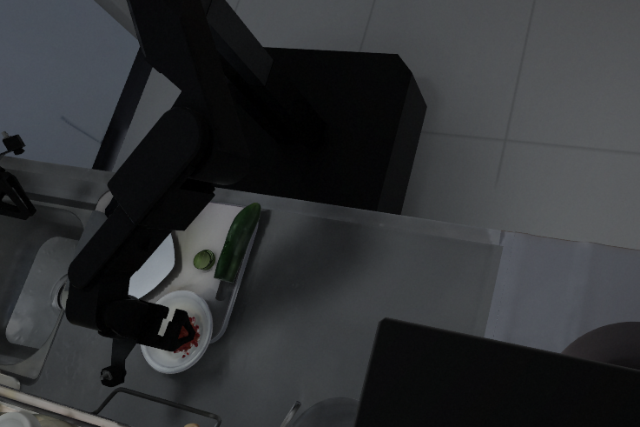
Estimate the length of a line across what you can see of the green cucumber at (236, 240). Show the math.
Real size ≈ 15.5 cm
Edge pixels: (221, 280), (252, 202)
Apparent size = √((252 - 221)² + (280 - 202)²) = 84 px
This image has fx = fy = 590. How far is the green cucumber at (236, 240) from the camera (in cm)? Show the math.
Depth = focal length × real size / apparent size = 590 × 15.5 / 84 = 108.9 cm
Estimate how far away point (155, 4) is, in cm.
81.9
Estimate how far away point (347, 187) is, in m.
1.738
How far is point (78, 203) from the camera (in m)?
1.285
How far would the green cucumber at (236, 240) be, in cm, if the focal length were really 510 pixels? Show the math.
Depth = focal length × real size / apparent size = 510 × 15.5 / 84 = 94.1 cm
